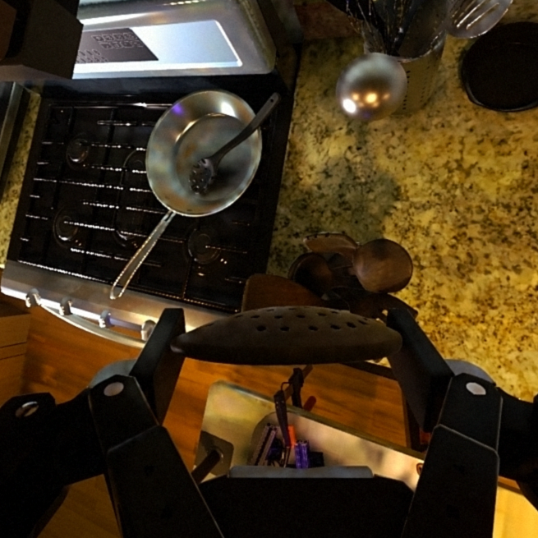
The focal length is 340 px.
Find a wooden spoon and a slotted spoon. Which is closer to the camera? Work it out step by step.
Wooden spoon: pixel (376, 263), depth ~ 43.3 cm
Slotted spoon: pixel (323, 334), depth ~ 9.2 cm
Depths: 9.2 < 43.3
Answer: slotted spoon
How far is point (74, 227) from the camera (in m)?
0.884
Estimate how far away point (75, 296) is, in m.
0.823
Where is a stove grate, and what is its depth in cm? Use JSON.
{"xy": [264, 172], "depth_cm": 70.9}
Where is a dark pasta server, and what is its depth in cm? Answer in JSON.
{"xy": [201, 181], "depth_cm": 73.2}
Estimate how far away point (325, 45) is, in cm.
70.8
